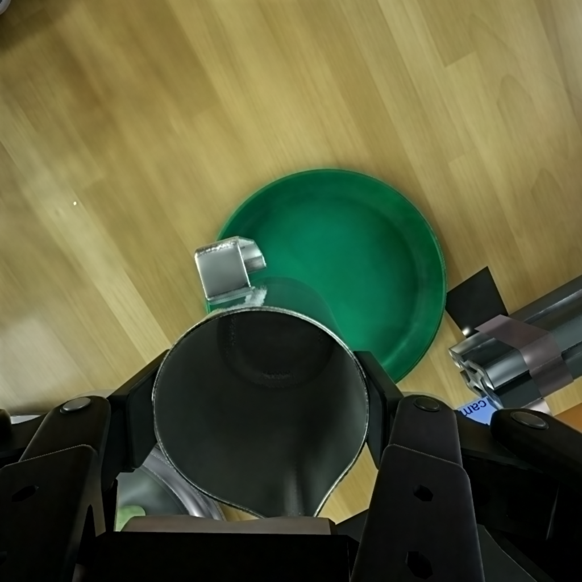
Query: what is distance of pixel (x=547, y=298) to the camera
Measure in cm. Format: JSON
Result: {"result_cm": 22.9}
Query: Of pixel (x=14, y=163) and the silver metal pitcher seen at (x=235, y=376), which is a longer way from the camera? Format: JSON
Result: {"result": "pixel (x=14, y=163)"}
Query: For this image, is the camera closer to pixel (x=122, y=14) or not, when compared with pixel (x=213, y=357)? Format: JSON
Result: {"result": false}
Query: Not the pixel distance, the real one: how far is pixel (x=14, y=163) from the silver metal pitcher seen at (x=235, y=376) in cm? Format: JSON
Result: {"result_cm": 24.2}
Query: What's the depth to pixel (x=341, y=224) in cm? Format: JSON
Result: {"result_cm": 21.9}
